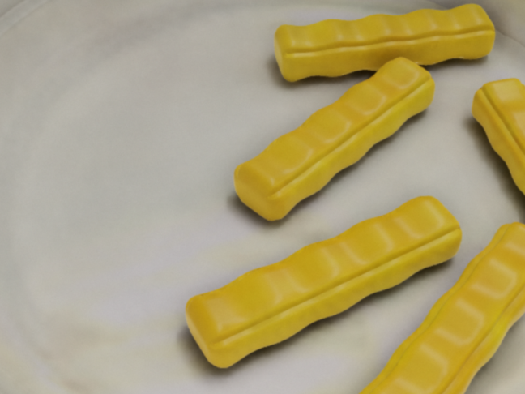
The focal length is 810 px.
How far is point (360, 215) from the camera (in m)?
0.162
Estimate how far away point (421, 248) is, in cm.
14.7
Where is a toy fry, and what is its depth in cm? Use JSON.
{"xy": [260, 313], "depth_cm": 13.4}
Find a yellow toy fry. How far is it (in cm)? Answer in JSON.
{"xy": [471, 21], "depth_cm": 19.0}
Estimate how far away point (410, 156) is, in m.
0.174
